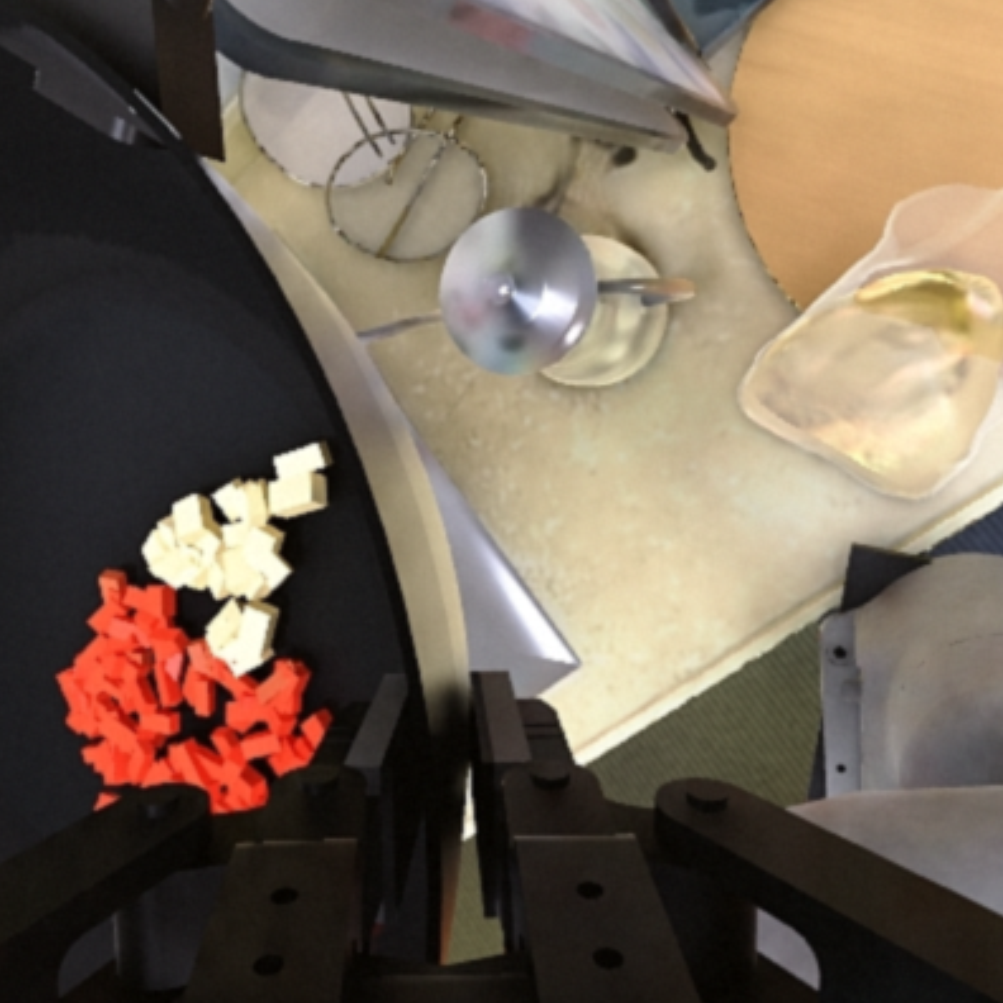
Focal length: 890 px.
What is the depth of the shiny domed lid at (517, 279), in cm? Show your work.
Actual size ≈ 9.2 cm
Opposite edges: (517, 207), (517, 374)
Apparent size = 374 − 207 = 167 px
Depth = focal length × actual size / apparent size = 890 × 9.2 / 167 = 49.0 cm
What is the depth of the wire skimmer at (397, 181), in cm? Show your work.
Actual size ≈ 11.1 cm
Opposite edges: (364, 252), (422, 129)
Apparent size = √((422 − 364)² + (252 − 129)²) = 136 px
Depth = focal length × actual size / apparent size = 890 × 11.1 / 136 = 72.6 cm
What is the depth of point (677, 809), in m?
0.103
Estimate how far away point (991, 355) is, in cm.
52.3
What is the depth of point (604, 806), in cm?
10.4
